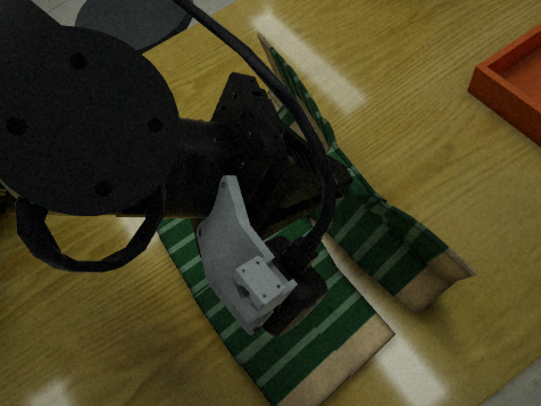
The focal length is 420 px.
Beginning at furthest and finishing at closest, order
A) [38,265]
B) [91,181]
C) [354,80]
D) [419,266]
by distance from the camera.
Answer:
[354,80] > [38,265] > [419,266] > [91,181]

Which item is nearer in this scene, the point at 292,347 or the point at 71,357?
the point at 292,347

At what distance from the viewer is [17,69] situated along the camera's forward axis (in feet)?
0.388

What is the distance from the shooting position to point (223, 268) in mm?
224

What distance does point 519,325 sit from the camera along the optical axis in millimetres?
362

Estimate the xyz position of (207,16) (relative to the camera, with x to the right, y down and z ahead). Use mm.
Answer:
(-30, -88, 198)

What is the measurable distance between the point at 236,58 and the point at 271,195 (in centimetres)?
39.2

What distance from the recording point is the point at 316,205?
0.933 feet

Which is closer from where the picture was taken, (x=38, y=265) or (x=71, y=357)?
(x=71, y=357)

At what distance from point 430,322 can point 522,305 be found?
0.082 metres

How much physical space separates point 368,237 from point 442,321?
3.90 inches

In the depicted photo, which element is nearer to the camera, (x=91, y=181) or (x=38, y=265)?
(x=91, y=181)

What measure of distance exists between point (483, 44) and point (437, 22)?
0.222ft

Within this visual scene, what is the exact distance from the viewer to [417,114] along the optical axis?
480 mm

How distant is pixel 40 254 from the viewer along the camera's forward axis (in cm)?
13.1

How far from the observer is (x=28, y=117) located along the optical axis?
0.119 metres

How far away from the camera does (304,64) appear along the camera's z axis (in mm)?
545

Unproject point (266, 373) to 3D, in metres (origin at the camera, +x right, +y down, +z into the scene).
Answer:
(-0.003, 0.152, 0.375)

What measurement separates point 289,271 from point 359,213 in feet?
0.633

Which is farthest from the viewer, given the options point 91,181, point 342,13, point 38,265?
point 342,13

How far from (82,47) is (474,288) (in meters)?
0.374

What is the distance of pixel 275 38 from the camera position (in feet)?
1.889

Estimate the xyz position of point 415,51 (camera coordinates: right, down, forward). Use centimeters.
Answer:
(18.1, -18.9, 52.3)
